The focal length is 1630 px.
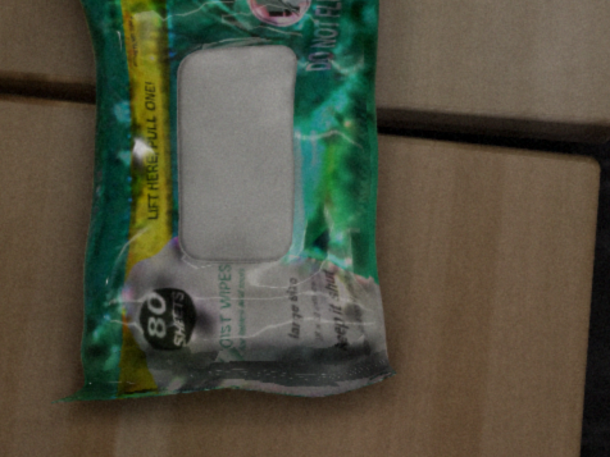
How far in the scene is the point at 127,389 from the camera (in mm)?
822

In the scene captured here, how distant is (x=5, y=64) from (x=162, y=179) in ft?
0.400

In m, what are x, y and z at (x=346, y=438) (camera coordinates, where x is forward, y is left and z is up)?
(0.834, -0.021, -0.108)

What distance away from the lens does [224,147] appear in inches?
32.24

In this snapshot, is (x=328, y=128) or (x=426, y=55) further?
(x=426, y=55)

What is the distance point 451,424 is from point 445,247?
0.306 ft

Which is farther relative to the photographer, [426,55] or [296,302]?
[426,55]

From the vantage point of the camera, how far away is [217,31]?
2.741 feet

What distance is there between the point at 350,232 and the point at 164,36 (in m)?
0.138

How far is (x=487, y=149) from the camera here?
871 mm

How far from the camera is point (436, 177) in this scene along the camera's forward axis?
86.6 cm

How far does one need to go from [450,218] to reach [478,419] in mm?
107

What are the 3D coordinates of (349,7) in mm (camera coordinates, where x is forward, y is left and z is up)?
(839, -23, 114)

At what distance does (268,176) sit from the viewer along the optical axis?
0.818 m

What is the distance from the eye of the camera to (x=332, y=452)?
2.732 feet

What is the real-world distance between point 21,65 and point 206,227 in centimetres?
14.9

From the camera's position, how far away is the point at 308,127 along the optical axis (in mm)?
825

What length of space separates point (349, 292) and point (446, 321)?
69mm

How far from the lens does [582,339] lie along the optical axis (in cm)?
84.9

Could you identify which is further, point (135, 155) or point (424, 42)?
point (424, 42)

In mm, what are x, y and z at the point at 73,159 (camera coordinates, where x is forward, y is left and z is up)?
(864, 122, 37)
